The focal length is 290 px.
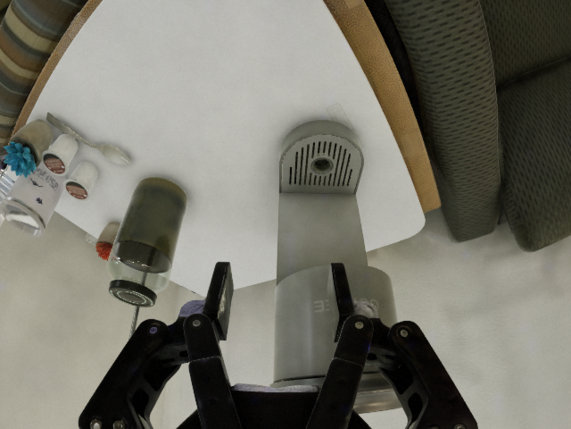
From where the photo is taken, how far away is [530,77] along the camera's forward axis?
0.435 m

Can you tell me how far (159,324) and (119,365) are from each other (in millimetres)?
25

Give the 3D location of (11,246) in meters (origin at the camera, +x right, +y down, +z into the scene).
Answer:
(-0.832, 0.096, 0.615)

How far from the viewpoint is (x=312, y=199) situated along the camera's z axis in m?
0.394

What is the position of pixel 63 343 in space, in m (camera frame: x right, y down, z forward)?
(-0.686, 0.399, 0.669)

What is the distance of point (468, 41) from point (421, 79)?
0.298 feet

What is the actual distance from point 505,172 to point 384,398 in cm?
53.4

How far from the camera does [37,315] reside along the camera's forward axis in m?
0.628

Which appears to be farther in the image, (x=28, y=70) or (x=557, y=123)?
(x=557, y=123)

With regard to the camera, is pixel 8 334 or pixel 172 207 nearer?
pixel 172 207

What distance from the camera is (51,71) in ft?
0.954

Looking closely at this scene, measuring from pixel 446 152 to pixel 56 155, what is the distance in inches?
24.01

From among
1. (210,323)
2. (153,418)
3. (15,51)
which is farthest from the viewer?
(153,418)

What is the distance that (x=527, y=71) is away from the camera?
45.5cm

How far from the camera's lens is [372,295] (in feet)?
0.677

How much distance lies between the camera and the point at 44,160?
1.038ft

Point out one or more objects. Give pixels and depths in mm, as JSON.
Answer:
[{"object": "silver spoon", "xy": [110, 150], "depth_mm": 368}, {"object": "dark jar", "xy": [139, 248], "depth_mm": 336}, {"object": "coffee pod", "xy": [62, 151], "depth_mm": 323}, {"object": "blue plant", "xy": [28, 151], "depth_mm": 281}]

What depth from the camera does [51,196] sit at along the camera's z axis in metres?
0.367
